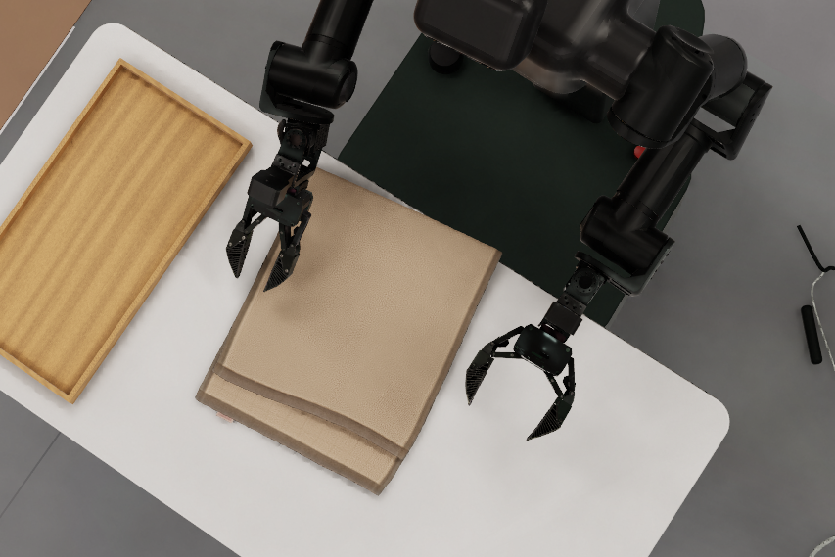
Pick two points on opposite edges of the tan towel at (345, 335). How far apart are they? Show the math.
Real size ≈ 41.7 cm
Edges: (290, 449), (409, 208)
Size in pixels = √((409 − 290)² + (449 − 208)²) = 269 px
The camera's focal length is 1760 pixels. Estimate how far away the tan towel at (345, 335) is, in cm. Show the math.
Depth = focal length × real size ÷ size in pixels = 1760 × 41.7 ÷ 269 = 272.8 cm
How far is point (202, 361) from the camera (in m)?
2.762
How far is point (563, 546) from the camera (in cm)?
264.7
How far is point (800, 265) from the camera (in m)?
3.475
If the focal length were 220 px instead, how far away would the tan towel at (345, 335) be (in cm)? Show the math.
Depth = focal length × real size ÷ size in pixels = 220 × 41.7 ÷ 269 = 34.1 cm
